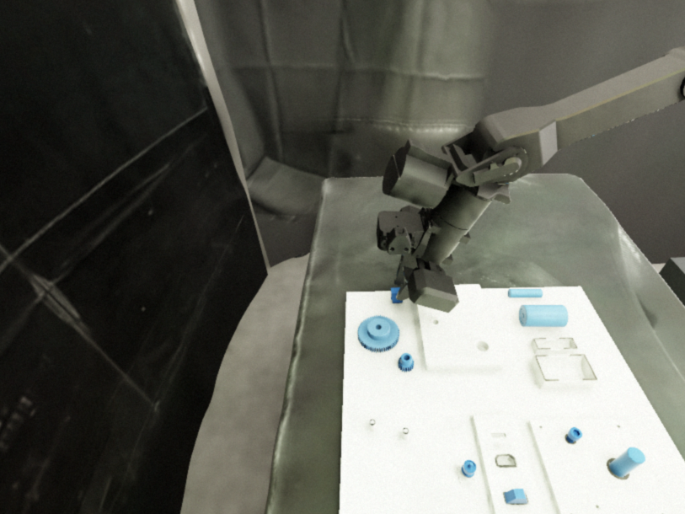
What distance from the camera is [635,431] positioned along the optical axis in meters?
0.413

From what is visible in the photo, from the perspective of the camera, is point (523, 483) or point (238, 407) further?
point (238, 407)

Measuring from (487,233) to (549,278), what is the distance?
14.6cm

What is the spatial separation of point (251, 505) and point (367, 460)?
839 mm

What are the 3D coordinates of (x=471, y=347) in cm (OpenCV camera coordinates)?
(18.2, 12.8, 50.1)

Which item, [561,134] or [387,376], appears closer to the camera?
[561,134]

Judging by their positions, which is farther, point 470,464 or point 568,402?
point 568,402

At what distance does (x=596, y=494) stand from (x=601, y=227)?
1.702 feet

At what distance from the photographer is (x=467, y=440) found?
0.421 m

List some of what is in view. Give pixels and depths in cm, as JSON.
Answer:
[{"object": "large blue cylinder", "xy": [535, 318], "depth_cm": 51.5}]

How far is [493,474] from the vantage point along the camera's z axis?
1.259ft

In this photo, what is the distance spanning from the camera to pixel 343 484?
1.300 feet

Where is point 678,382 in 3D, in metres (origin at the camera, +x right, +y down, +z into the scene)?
(0.443, 0.166, 0.459)

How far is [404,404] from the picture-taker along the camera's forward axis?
1.510 feet

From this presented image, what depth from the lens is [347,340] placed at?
54.2 cm

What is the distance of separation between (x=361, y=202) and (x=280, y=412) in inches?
32.07

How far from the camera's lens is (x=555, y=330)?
527mm

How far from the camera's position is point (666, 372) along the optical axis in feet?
1.548
